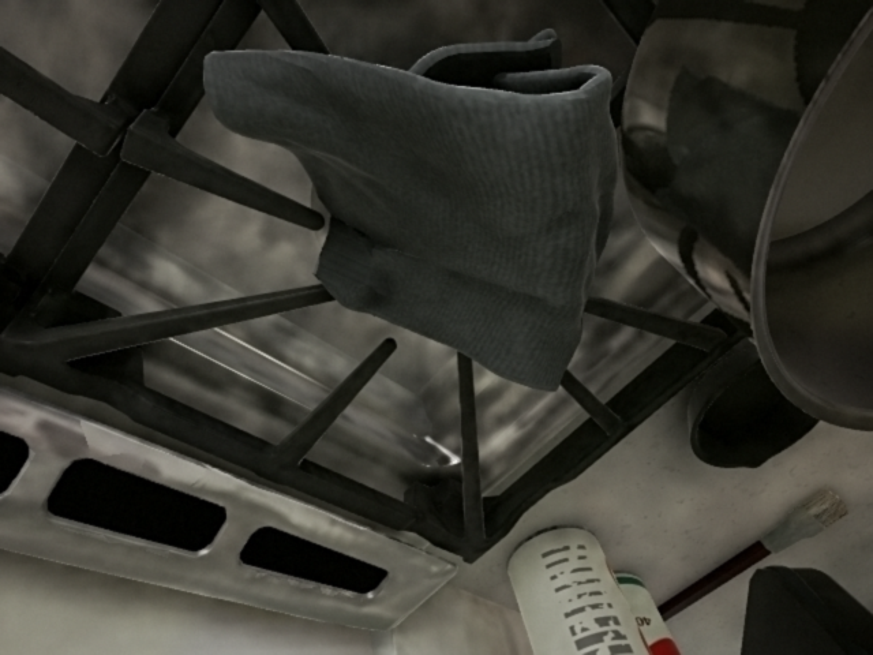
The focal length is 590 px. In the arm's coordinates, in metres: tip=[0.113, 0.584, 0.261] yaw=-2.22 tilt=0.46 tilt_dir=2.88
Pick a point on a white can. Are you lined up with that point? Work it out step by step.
White can: pixel (584, 605)
Where the gripper would land: (317, 161)
Offset right in the image ≈ 0.138 m
Offset up in the image ≈ -0.298 m
Image right, in the arm's axes = (cos(yaw), sin(yaw)) = (cos(-2.22), sin(-2.22)) = (-0.605, -0.797)
Image up, in the arm's axes = (-sin(yaw), cos(yaw)) = (0.797, -0.605)
Move = offset right * image right + offset up * image up = 0.138 * (-0.605, -0.797) + (-0.298) * (0.797, -0.605) = (-0.321, 0.070) m
Goal = tip + move = (0.113, 0.584) + (-0.321, 0.070) = (-0.208, 0.654) m
Length of the move = sqrt((-0.321)^2 + 0.070^2) = 0.329 m
Lined up (within 0.02 m)? 0.329 >= 0.02, so no
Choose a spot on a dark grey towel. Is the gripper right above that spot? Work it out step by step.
Dark grey towel: pixel (453, 227)
Where the gripper would land: (317, 161)
Offset right in the image ≈ 0.040 m
Offset up in the image ≈ -0.010 m
Image right, in the arm's axes = (cos(yaw), sin(yaw)) = (cos(-2.22), sin(-2.22)) = (-0.605, -0.797)
Image up, in the arm's axes = (-sin(yaw), cos(yaw)) = (0.797, -0.605)
Move = offset right * image right + offset up * image up = 0.040 * (-0.605, -0.797) + (-0.010) * (0.797, -0.605) = (-0.032, -0.026) m
Goal = tip + move = (0.113, 0.584) + (-0.032, -0.026) = (0.081, 0.558) m
Length of the move = sqrt((-0.032)^2 + (-0.026)^2) = 0.041 m
Lined up (within 0.02 m)? 0.041 >= 0.02, so no
